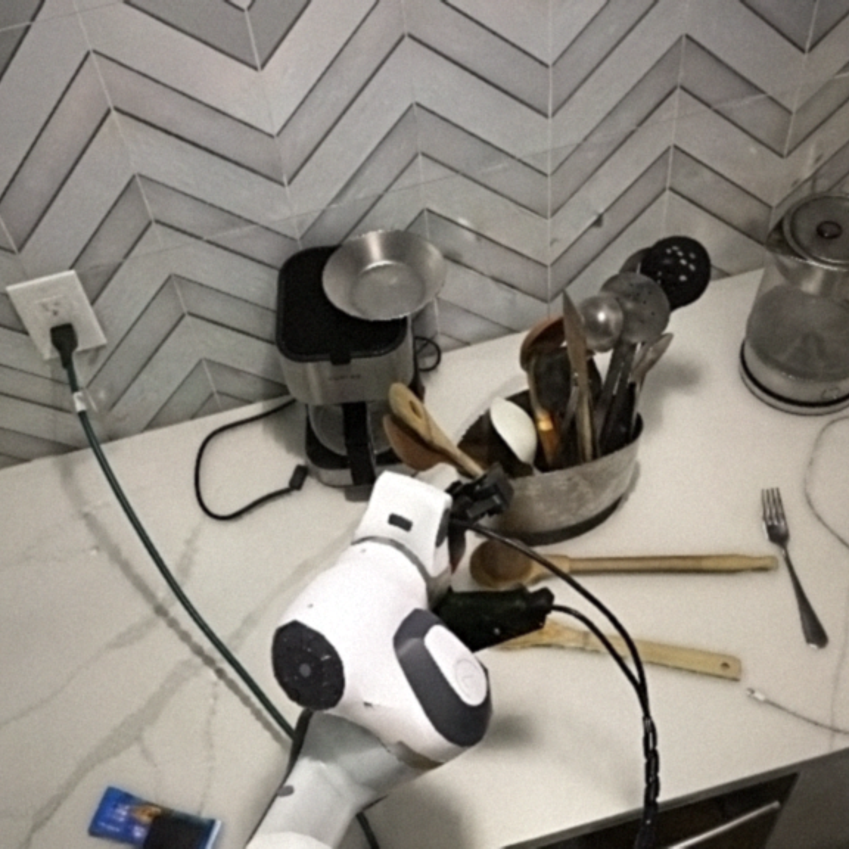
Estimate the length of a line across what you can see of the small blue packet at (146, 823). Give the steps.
Physical size ≈ 13.1 cm
Opposite edges: (97, 808), (213, 844)
Size in the image = √((213 − 97)² + (844 − 808)²) = 121 px
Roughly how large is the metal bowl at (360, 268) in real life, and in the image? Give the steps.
Physical size ≈ 13.4 cm
Opposite edges: (322, 275), (446, 275)
Size in the image = 446 − 322 = 124 px
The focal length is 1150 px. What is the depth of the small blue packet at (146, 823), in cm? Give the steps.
Depth = focal length × physical size / size in the image = 1150 × 13.1 / 121 = 124.5 cm
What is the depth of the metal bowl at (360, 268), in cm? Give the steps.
Depth = focal length × physical size / size in the image = 1150 × 13.4 / 124 = 124.3 cm
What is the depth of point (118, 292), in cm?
131.2
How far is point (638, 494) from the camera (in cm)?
136.1
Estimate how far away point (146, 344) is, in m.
1.387
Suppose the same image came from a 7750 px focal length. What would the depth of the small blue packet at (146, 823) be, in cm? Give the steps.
Depth = focal length × physical size / size in the image = 7750 × 13.1 / 121 = 839.0 cm
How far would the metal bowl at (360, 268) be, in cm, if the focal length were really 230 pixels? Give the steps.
Depth = focal length × physical size / size in the image = 230 × 13.4 / 124 = 24.9 cm
